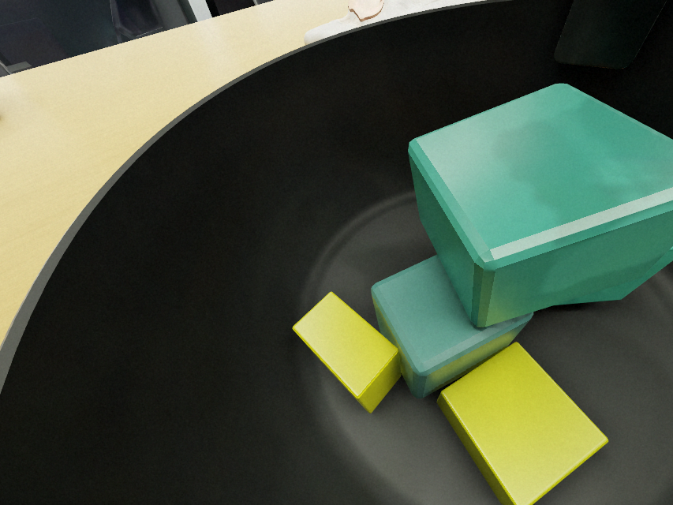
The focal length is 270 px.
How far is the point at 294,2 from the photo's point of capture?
0.586m

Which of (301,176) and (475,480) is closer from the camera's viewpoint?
(475,480)

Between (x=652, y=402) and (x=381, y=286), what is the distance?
8.1 centimetres

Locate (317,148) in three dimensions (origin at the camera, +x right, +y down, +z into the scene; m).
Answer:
(-0.006, -0.042, 0.112)

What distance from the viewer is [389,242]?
0.119m

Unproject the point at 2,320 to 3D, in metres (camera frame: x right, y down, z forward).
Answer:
(-0.151, 0.032, 0.143)

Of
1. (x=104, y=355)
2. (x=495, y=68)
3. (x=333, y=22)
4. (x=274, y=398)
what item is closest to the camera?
(x=104, y=355)

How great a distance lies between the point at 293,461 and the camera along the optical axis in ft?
0.222

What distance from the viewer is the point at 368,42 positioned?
9.8cm

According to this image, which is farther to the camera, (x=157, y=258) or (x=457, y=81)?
(x=457, y=81)

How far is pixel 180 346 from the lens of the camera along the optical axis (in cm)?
6.4

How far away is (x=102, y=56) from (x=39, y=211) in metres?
0.444

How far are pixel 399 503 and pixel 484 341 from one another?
48mm

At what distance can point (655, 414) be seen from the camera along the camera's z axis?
0.211 feet

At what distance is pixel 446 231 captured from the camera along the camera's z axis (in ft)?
0.168

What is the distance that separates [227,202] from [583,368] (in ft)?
0.393

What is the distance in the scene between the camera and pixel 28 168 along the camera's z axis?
0.248m
